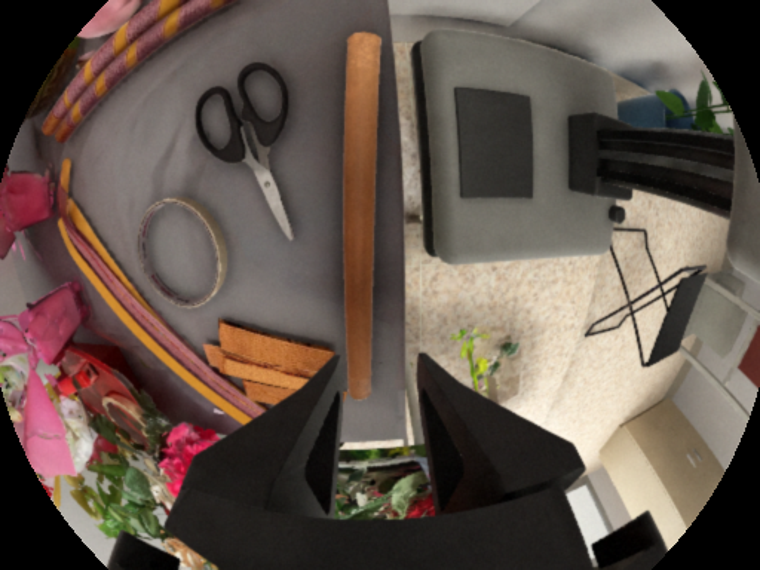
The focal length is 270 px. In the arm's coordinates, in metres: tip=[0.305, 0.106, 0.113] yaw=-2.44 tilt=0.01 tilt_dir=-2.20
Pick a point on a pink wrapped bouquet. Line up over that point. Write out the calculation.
Pink wrapped bouquet: pixel (79, 316)
Spot straight below the gripper: (375, 289)
Error right in the picture: about -0.316 m
Error up in the picture: about -0.014 m
Picture right, in the arm's axes = (cos(yaw), sin(yaw)) = (cos(-2.44), sin(-2.44)) = (-0.764, -0.645)
Picture up, in the arm's axes = (-sin(yaw), cos(yaw)) = (0.645, -0.764)
Move = error right * picture right + error up * picture up = -0.316 * (-0.764, -0.645) + (-0.014) * (0.645, -0.764) = (0.232, 0.215) m
Target = tip + move = (0.305, 0.106) + (0.232, 0.215) = (0.537, 0.321) m
Distance to move = sqrt(0.232^2 + 0.215^2) = 0.316 m
Lined up before moving (within 0.02 m)? 0.316 >= 0.02, so no
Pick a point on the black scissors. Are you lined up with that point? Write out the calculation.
Black scissors: pixel (270, 131)
Spot straight below the gripper: (375, 289)
Error right in the picture: about -0.058 m
Error up in the picture: about 0.104 m
Picture right, in the arm's axes = (cos(yaw), sin(yaw)) = (cos(-2.44), sin(-2.44)) = (-0.764, -0.645)
Picture up, in the arm's axes = (-sin(yaw), cos(yaw)) = (0.645, -0.764)
Move = error right * picture right + error up * picture up = -0.058 * (-0.764, -0.645) + 0.104 * (0.645, -0.764) = (0.111, -0.042) m
Target = tip + move = (0.305, 0.106) + (0.111, -0.042) = (0.416, 0.064) m
Distance to move = sqrt(0.111^2 + (-0.042)^2) = 0.119 m
Lined up (within 0.02 m)? 0.119 >= 0.02, so no
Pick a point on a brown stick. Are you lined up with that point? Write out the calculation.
Brown stick: pixel (359, 333)
Spot straight below the gripper: (375, 289)
Error right in the picture: about -0.011 m
Error up in the picture: about -0.022 m
Picture right, in the arm's axes = (cos(yaw), sin(yaw)) = (cos(-2.44), sin(-2.44)) = (-0.764, -0.645)
Picture up, in the arm's axes = (-sin(yaw), cos(yaw)) = (0.645, -0.764)
Move = error right * picture right + error up * picture up = -0.011 * (-0.764, -0.645) + (-0.022) * (0.645, -0.764) = (-0.006, 0.024) m
Target = tip + move = (0.305, 0.106) + (-0.006, 0.024) = (0.299, 0.130) m
Distance to move = sqrt((-0.006)^2 + 0.024^2) = 0.025 m
Lined up (within 0.02 m)? 0.025 >= 0.02, so no
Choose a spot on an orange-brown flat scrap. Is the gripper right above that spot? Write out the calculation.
Orange-brown flat scrap: pixel (299, 356)
Spot straight below the gripper: (375, 289)
Error right in the picture: about -0.058 m
Error up in the picture: about -0.050 m
Picture right, in the arm's axes = (cos(yaw), sin(yaw)) = (cos(-2.44), sin(-2.44)) = (-0.764, -0.645)
Picture up, in the arm's axes = (-sin(yaw), cos(yaw)) = (0.645, -0.764)
Move = error right * picture right + error up * picture up = -0.058 * (-0.764, -0.645) + (-0.050) * (0.645, -0.764) = (0.012, 0.076) m
Target = tip + move = (0.305, 0.106) + (0.012, 0.076) = (0.317, 0.182) m
Distance to move = sqrt(0.012^2 + 0.076^2) = 0.077 m
Lined up (within 0.02 m)? 0.077 >= 0.02, so no
